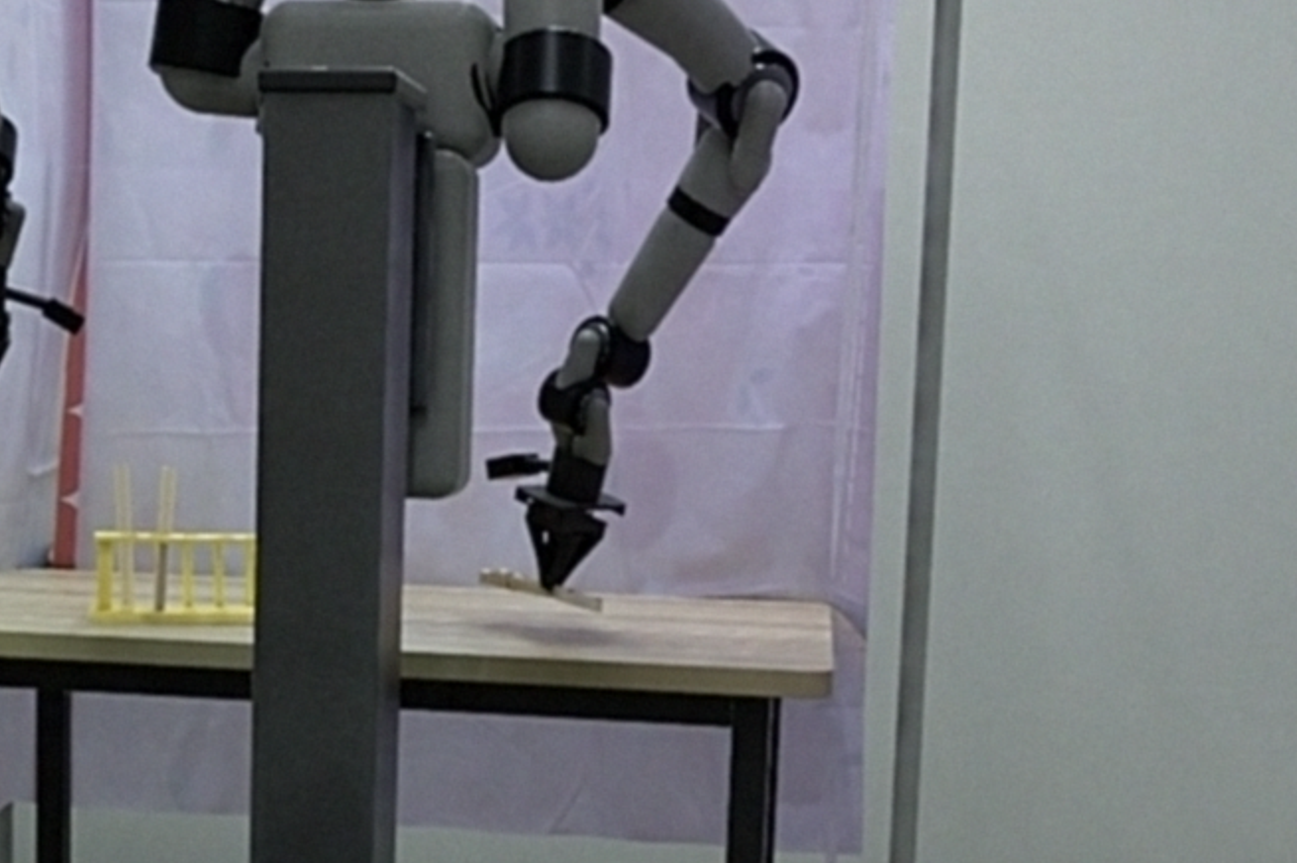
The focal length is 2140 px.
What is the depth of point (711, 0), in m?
1.87
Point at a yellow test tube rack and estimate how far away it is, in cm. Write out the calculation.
Pixel: (230, 612)
Edges: (171, 621), (172, 534)
Apparent size = √((172 - 171)² + (621 - 534)²) = 87 px
Actual size ≈ 8.7 cm
Depth = focal length × actual size / apparent size = 2140 × 8.7 / 87 = 214.0 cm
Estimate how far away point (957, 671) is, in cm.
352.3
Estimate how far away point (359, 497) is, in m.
1.66
